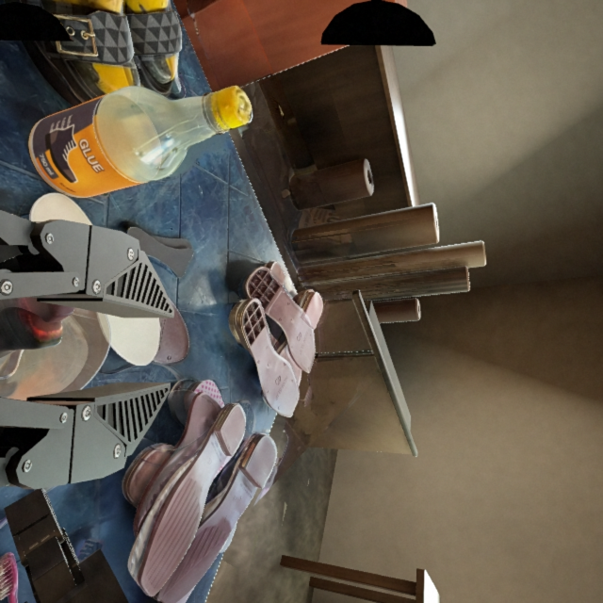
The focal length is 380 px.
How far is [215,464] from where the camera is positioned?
1.825ft

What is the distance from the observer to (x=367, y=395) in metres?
1.91

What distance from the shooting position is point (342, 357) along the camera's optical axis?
1733 millimetres

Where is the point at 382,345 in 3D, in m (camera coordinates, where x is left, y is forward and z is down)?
(-0.409, 1.905, 0.220)

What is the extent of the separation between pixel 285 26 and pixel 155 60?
101.6 centimetres

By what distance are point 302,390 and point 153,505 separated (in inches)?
63.00

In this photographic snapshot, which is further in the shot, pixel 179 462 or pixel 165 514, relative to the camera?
pixel 179 462

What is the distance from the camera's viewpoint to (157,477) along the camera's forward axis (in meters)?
0.46

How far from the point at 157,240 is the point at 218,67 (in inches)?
47.85

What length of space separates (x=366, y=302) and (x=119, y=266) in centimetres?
166.4

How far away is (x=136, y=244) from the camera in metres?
0.16

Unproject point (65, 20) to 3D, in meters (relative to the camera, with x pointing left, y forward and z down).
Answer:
(0.242, 0.389, -0.288)

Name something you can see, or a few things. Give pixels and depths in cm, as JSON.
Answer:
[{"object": "glue bottle", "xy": [153, 124], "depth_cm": 35.8}]

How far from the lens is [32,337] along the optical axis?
278 mm

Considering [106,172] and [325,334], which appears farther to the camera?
[325,334]

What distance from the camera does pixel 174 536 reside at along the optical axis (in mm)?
468

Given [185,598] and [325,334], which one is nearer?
[185,598]

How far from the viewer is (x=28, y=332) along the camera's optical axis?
0.28 metres
